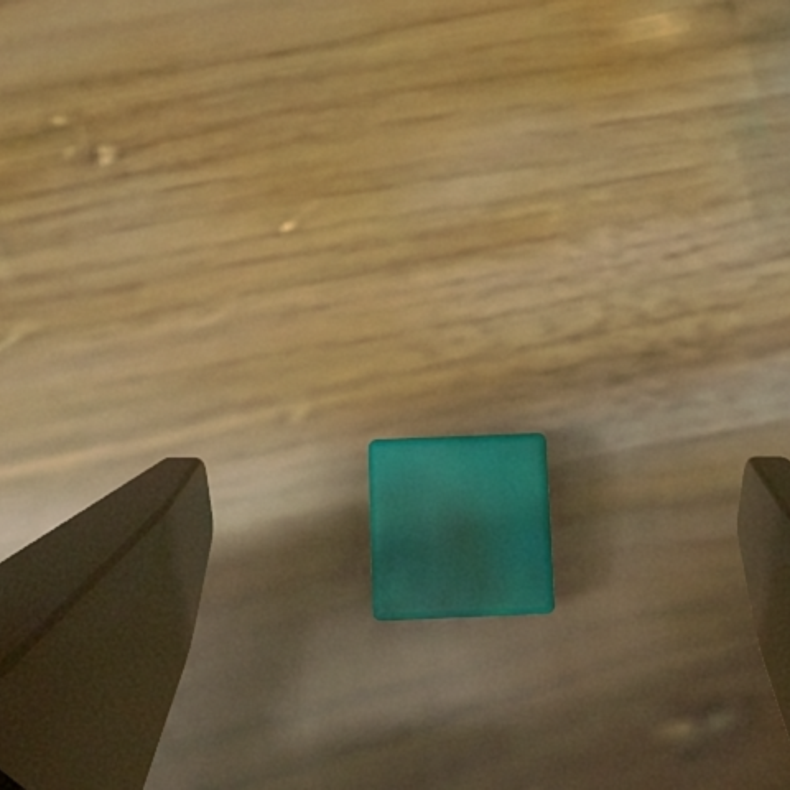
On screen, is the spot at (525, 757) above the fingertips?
no
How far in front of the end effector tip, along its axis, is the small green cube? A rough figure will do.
0.02m
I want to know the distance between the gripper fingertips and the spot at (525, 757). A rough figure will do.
0.06m
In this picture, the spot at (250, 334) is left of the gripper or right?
left
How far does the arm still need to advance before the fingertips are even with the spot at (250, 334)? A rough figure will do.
0.06m
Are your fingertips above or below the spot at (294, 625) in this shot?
above
